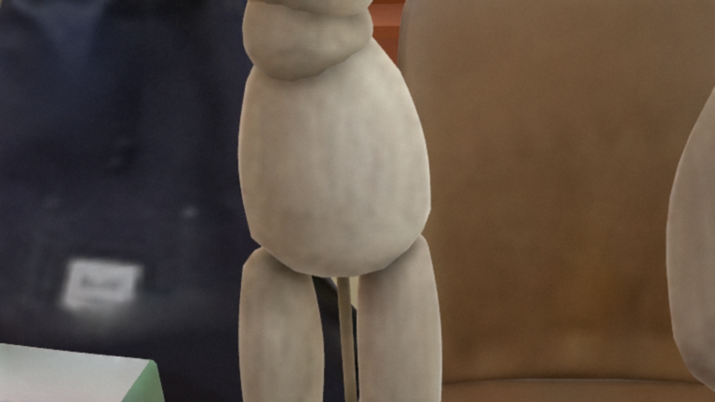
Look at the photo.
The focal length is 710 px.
[request] Looking at this photo, what's the depth of the point at <449, 263>? In centimeters, please.
[reply] 78.9 cm
[request] Is the gap between the camera and the point at <538, 78> smaller than 48 cm? Answer yes or no.
[reply] no
[request] The point at <604, 285> nearer to the lens than the point at <52, 239>? Answer yes or no.
[reply] no
[request] Between the point at <615, 383> and the point at <411, 247>, which is at greater depth?
[reply] the point at <615, 383>
[request] Distance from camera to the point at <200, 323>: does it exceed 50 cm? Answer yes or no.
[reply] yes
